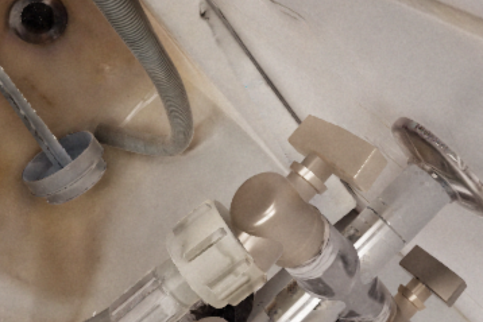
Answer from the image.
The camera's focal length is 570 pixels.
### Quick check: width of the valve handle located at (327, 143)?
approx. 1.4 cm

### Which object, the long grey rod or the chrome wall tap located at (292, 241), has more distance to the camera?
the long grey rod

